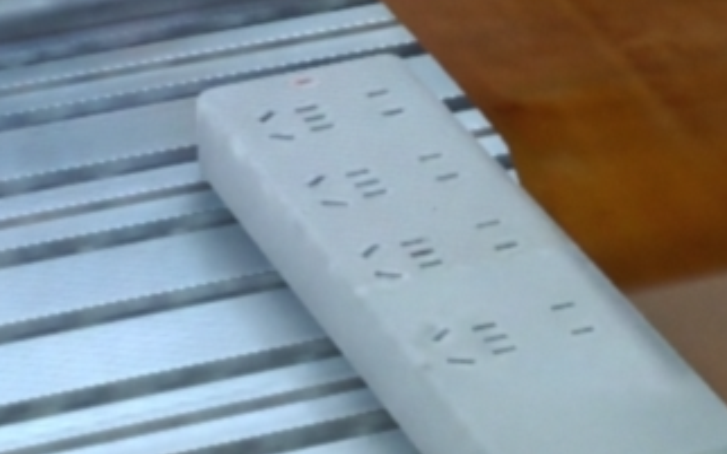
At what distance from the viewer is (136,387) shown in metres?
0.93

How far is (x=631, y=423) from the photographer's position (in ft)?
2.83

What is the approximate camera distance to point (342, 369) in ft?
3.05

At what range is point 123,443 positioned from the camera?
2.945 ft

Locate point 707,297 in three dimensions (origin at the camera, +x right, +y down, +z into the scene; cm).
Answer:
(10.8, 2.2, 96.3)

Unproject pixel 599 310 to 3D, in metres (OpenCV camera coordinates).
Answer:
(0.070, 0.025, 0.906)

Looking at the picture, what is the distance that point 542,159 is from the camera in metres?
1.03

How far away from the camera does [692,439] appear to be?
856 mm

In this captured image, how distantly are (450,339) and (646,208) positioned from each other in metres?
0.14

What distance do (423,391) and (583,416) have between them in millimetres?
48

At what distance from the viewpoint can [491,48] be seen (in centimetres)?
108.9

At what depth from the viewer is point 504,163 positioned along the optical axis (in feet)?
3.39
